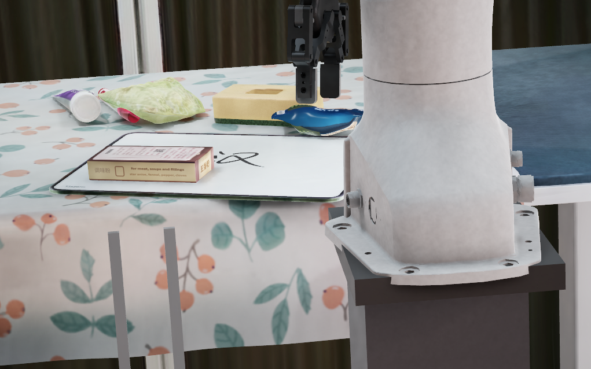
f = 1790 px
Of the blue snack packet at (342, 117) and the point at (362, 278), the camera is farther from the blue snack packet at (342, 117).
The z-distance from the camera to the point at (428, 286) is 4.7 feet.
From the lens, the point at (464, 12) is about 4.8 feet away.
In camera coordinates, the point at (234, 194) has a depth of 5.7 feet.
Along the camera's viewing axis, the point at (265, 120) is 6.6 feet out.
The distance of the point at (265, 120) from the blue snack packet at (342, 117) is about 0.4 feet.
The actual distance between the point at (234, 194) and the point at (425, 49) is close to 1.1 feet.
